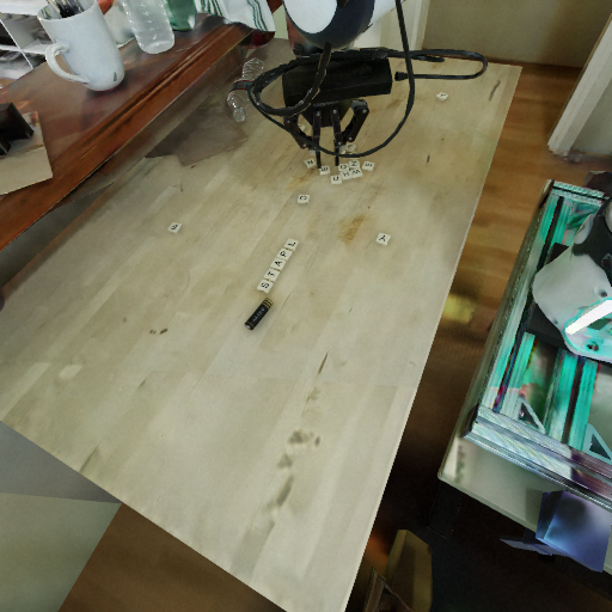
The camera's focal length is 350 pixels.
> depth from camera for the upright bottle at [152, 41]
Answer in cm.
60.3 cm
> How far apart are the white mug at [83, 42] and the upright bottle at [152, 41] in real space, point to point? Answer in cm.
14.1 cm
> Straight-line distance, the black battery at [256, 319] to the cardboard sheet at [25, 160]? Answer in cm.
37.6 cm
> Let me know the depth of the black battery at [256, 319]. Answer in cm.
48.7 cm
> What's the depth of the cardboard sheet at [25, 160] in this frame? Answer in cm.
47.5 cm
> Does the camera see the spot at [574, 130] at a greater distance than the white mug at [83, 42]?
yes
